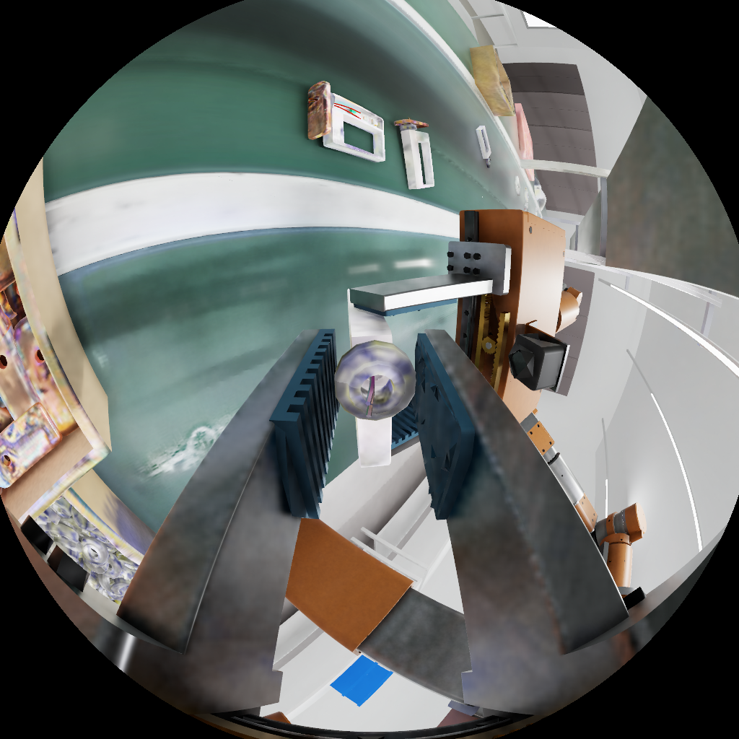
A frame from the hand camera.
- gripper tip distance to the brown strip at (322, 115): 0.232 meters
